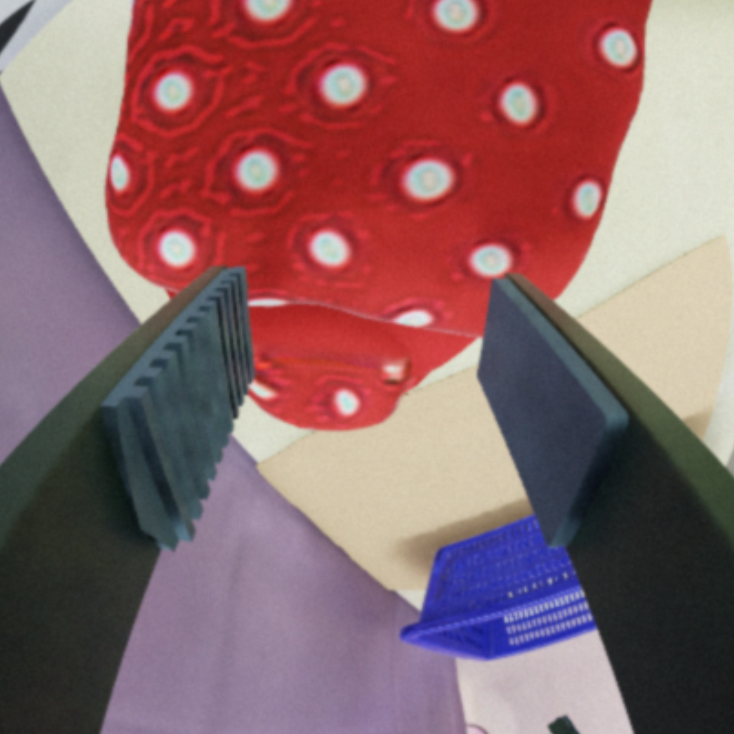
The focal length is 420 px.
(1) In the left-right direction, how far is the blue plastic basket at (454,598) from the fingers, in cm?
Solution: right: 8.1
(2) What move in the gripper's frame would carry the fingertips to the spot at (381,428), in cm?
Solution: right: 1.2, down: 16.1 and forward: 16.6
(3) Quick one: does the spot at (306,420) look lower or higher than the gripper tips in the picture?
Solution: Lower.
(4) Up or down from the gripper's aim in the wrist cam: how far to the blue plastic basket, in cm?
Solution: down: 33.9
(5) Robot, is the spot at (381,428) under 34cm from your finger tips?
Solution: Yes.
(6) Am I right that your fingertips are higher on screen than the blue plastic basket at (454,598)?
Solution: Yes.
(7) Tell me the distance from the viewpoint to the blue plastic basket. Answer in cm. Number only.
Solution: 33.3
